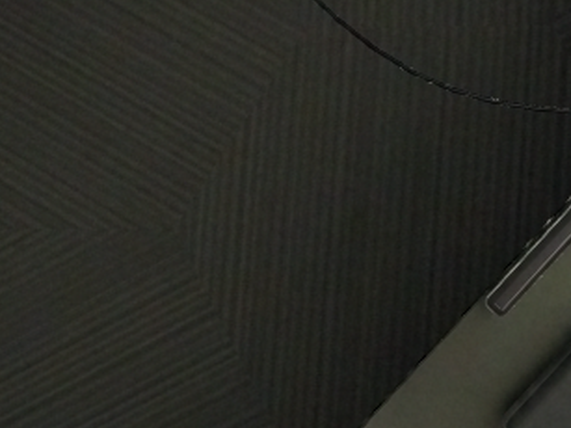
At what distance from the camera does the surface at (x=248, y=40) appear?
I'd estimate 1.71 metres.

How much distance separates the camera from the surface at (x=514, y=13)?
Depth: 1.67 metres.

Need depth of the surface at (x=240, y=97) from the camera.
Close to 1.71 metres.

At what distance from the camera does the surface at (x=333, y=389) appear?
Roughly 1.68 metres from the viewpoint.

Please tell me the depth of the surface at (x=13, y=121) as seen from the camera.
It's 1.75 metres away.

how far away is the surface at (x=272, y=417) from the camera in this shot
Maybe 1.69 metres.

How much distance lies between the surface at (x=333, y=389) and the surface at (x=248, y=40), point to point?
Around 0.56 metres.

